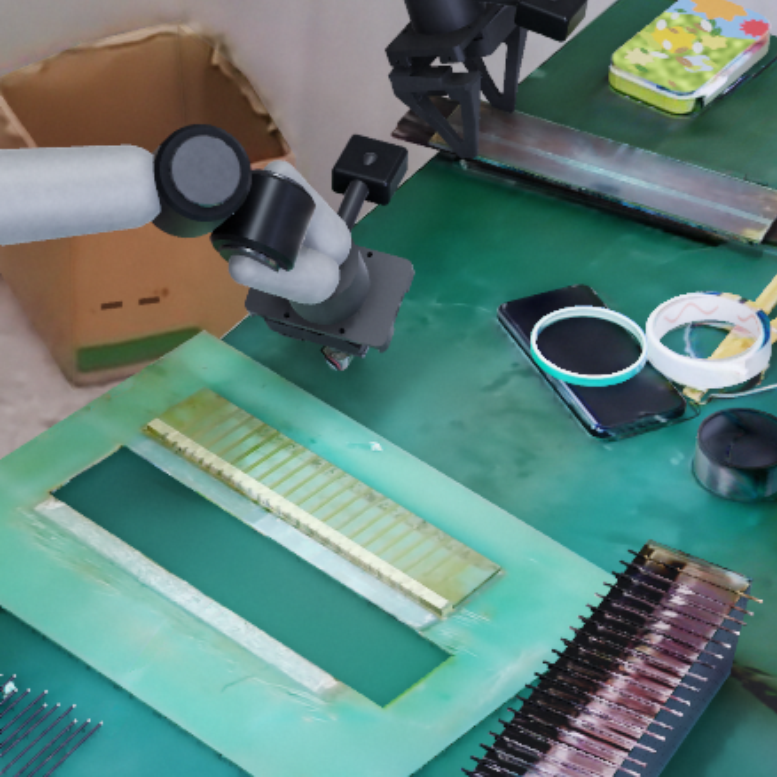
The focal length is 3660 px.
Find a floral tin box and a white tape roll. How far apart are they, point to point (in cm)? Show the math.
Floral tin box: pixel (671, 77), depth ≈ 283.4 cm
White tape roll: pixel (747, 314), depth ≈ 260.5 cm
Offset across the image ≈ 18.9 cm
Depth offset = 283.4 − 260.5 = 22.9 cm
Straight-line distance = √(offset across the image² + depth offset²) = √(18.9² + 22.9²) = 29.7 cm
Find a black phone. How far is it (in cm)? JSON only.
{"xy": [595, 414], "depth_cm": 252.2}
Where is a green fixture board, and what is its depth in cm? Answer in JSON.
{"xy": [325, 518], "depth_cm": 242.4}
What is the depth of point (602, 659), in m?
2.216
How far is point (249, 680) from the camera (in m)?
2.304
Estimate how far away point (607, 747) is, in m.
2.156
